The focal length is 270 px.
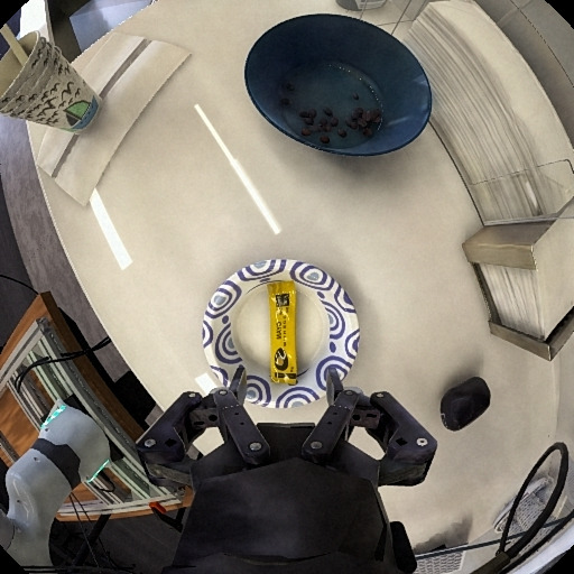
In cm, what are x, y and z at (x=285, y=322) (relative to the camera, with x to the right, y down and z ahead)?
(-0.2, 3.4, 25.8)

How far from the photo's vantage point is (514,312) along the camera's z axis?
0.236 metres

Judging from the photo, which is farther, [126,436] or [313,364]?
[126,436]

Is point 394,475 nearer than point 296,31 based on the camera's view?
Yes

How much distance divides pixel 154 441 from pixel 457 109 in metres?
0.373

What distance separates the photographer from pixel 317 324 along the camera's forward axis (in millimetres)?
277

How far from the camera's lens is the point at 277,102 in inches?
9.23

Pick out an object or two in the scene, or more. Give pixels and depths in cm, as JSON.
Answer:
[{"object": "yellow condiment packet", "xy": [279, 354], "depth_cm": 26.1}, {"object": "paper cup", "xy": [62, 95], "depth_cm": 15.1}, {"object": "blue bowl", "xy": [323, 71], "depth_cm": 23.3}, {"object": "folded paper towel", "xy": [77, 165], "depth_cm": 23.7}, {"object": "clear acrylic napkin holder", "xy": [553, 185], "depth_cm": 13.6}, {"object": "metal napkin holder", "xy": [479, 250], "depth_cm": 23.9}]

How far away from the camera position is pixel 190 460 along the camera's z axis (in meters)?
0.099

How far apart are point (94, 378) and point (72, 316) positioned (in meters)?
1.060

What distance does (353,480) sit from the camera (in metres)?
0.067

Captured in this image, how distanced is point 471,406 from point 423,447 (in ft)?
0.780

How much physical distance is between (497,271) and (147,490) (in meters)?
0.783

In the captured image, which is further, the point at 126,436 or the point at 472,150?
the point at 126,436

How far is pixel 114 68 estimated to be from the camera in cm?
21.9

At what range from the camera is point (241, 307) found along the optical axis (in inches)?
10.70

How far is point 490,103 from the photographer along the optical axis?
15.7 centimetres

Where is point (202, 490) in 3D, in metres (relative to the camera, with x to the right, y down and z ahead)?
(-0.027, 0.065, 0.065)
